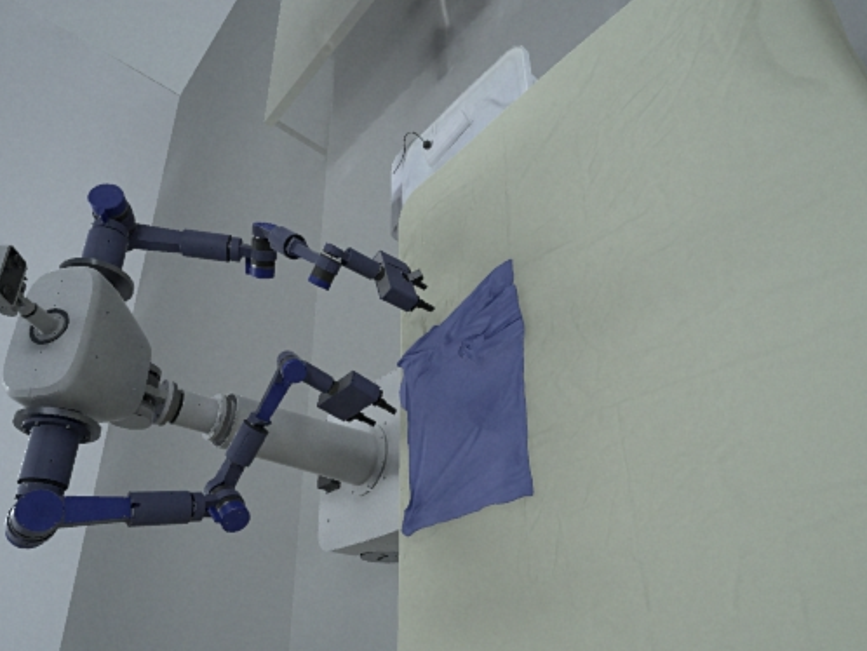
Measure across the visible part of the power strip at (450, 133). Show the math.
Actual size ≈ 20.5 cm
Opposite edges: (426, 160), (466, 116)
Size in the image = √((466 − 426)² + (160 − 116)²) = 59 px
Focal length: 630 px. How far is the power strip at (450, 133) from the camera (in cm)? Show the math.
Depth = focal length × actual size ÷ size in the image = 630 × 20.5 ÷ 59 = 218.9 cm
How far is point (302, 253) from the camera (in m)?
1.496
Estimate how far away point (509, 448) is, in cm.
137.4
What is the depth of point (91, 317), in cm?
135.3
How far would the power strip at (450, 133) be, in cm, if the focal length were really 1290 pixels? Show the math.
Depth = focal length × actual size ÷ size in the image = 1290 × 20.5 ÷ 59 = 448.2 cm
